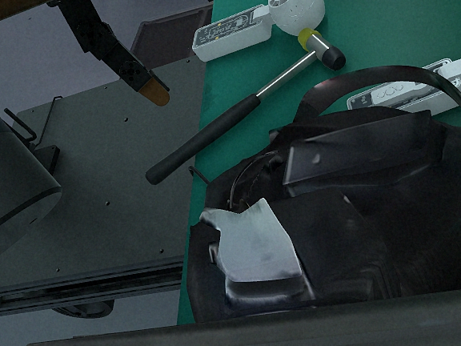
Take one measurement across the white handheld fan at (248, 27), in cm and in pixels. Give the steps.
Real span ~ 17.5 cm
Edges: (192, 43), (324, 6)
Span in pixels = sqrt((324 - 192)**2 + (43 - 6)**2) = 137 px
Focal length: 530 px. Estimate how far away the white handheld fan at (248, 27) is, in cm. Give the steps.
Depth = focal length * real span / span in pixels = 530 * 17.5 / 137 = 67.7 cm
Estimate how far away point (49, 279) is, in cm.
104.8
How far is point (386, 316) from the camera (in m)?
0.303
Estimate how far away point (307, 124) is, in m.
0.483
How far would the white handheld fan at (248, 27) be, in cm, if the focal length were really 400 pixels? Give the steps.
Depth = focal length * real span / span in pixels = 400 * 17.5 / 137 = 51.1 cm
